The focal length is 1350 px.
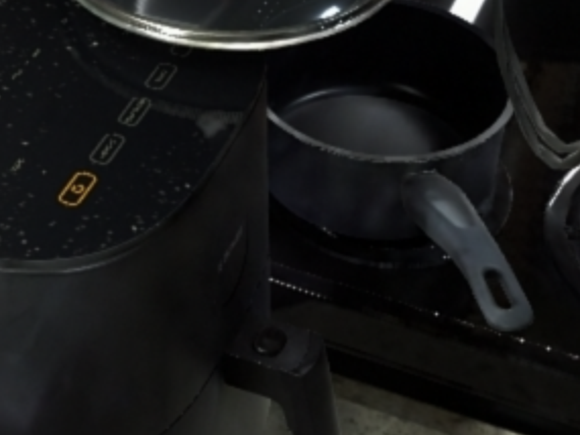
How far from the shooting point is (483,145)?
2.980 ft

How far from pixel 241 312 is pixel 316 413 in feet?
0.221

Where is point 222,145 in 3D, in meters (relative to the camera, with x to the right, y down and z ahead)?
(-0.032, -0.035, 0.647)

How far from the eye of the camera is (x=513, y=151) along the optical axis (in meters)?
1.040

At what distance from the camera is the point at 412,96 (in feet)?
3.450

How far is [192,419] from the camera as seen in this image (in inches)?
27.84

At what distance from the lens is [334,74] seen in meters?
1.049

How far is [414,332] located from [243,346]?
0.185 m

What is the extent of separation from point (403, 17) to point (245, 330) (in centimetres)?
36.7

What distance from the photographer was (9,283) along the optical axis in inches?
23.00

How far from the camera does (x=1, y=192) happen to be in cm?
60.6

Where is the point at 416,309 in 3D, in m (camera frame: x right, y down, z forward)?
(0.081, 0.059, 0.889)

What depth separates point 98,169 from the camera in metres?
0.625

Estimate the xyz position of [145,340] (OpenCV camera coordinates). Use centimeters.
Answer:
(-6.8, 5.8, 63.7)

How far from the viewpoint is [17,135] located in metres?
0.637
